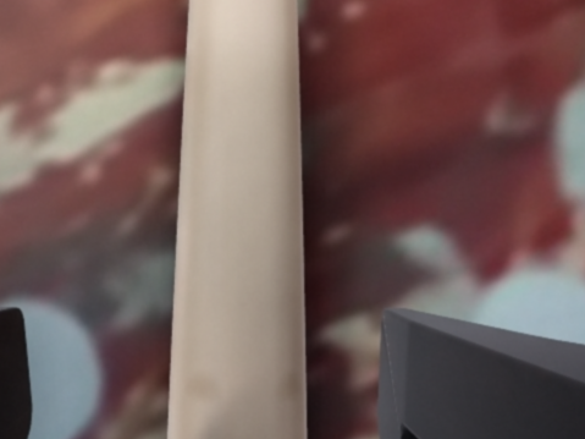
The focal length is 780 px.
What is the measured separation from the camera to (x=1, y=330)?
78 millimetres

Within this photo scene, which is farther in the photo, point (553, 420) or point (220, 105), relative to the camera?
point (220, 105)

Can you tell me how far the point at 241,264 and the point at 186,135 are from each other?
2.2 centimetres

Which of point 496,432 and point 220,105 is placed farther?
point 220,105

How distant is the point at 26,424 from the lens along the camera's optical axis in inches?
3.43

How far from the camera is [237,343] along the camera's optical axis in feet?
0.366

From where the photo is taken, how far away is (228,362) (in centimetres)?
11.1

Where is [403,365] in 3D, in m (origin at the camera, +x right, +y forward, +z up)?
(0.010, 0.071, -0.013)

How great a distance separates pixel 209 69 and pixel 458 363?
0.077m

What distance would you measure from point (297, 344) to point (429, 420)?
0.055m

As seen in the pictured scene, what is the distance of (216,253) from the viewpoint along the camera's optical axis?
114mm

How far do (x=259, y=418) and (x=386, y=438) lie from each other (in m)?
0.032

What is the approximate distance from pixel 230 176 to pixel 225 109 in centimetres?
1.0

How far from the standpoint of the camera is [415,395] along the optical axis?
2.62 inches

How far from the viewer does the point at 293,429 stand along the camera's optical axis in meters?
0.114

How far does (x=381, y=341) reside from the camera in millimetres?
86

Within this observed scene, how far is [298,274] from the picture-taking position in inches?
4.68

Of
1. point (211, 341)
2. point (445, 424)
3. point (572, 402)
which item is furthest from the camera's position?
point (211, 341)

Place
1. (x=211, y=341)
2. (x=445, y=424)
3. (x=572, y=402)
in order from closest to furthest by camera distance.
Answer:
(x=572, y=402), (x=445, y=424), (x=211, y=341)

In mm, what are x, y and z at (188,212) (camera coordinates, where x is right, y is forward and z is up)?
(-16, 117, 1)

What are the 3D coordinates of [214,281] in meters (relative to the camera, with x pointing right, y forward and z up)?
(-0.011, 0.113, -0.009)

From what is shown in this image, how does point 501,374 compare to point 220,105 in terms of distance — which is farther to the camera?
point 220,105

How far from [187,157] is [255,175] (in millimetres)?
11
